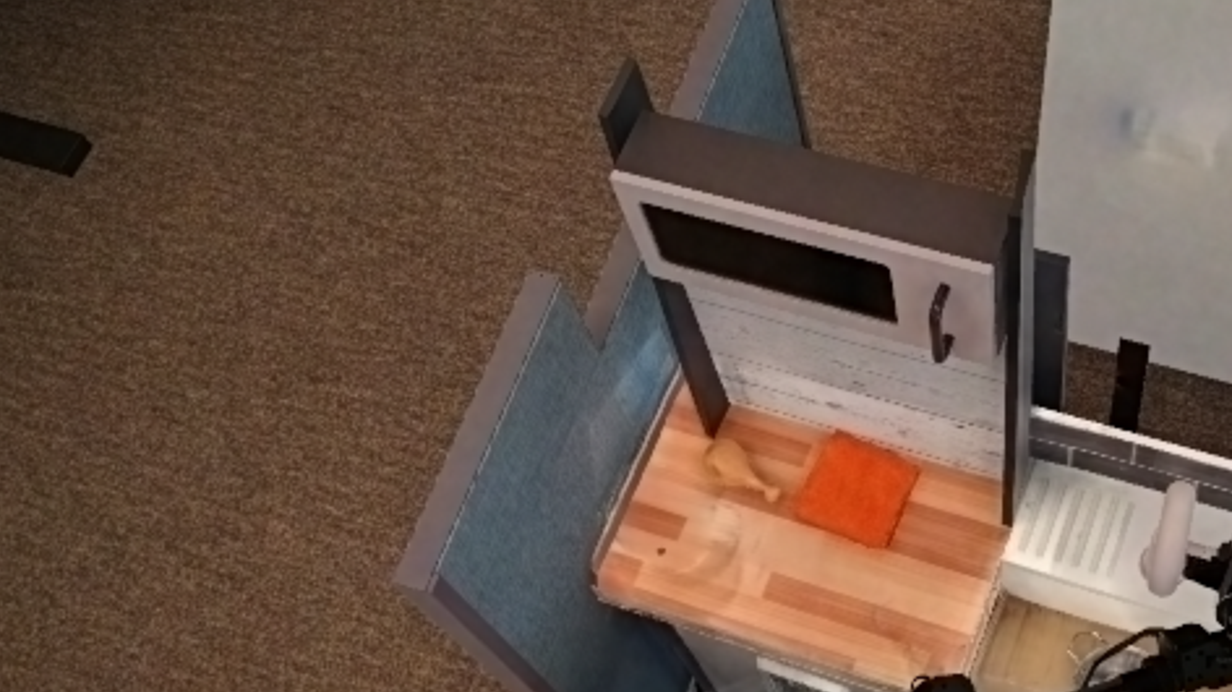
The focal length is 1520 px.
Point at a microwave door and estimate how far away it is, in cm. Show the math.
Location: (669, 241)
Endpoints: (629, 227), (993, 321)
Span in pixels = √((993 - 629)² + (321 - 227)²) = 376 px
True span ≈ 31.9 cm
Depth = focal length × true span / span in pixels = 1520 × 31.9 / 376 = 129.0 cm
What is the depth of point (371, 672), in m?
2.164
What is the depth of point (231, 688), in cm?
218.1
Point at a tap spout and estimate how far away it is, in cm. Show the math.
Location: (1173, 539)
Endpoints: (1159, 597), (1184, 481)
Span in pixels = √((1184 - 1159)² + (597 - 481)²) = 119 px
True span ≈ 10.5 cm
Depth = focal length × true span / span in pixels = 1520 × 10.5 / 119 = 134.1 cm
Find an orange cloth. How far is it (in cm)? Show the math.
Location: (873, 510)
Endpoints: (811, 470), (902, 510)
Span in pixels = √((902 - 811)² + (510 - 470)²) = 99 px
True span ≈ 10.6 cm
Depth = focal length × true span / span in pixels = 1520 × 10.6 / 99 = 162.7 cm
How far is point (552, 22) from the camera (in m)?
2.624
